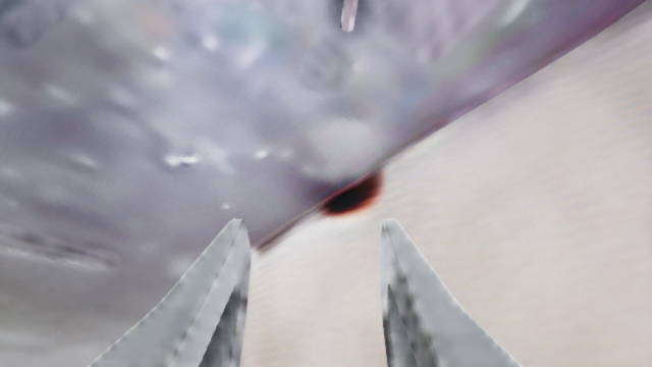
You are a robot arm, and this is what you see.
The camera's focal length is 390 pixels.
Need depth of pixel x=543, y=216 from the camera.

Looking through the camera, pixel x=543, y=216 is about 15.8 centimeters away.

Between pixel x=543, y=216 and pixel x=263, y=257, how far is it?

Pixel x=263, y=257 and pixel x=543, y=216 are 18.2 centimeters apart.

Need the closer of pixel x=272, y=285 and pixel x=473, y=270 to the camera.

In the comparison between pixel x=272, y=285 and pixel x=473, y=270, the closer to the camera is pixel x=473, y=270.

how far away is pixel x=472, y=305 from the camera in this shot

Pixel x=472, y=305 appears at a camera distance of 16.0 centimeters.

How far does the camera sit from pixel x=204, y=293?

The camera sees pixel x=204, y=293 at a depth of 6.8 centimeters.

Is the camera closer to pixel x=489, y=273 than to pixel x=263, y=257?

Yes.

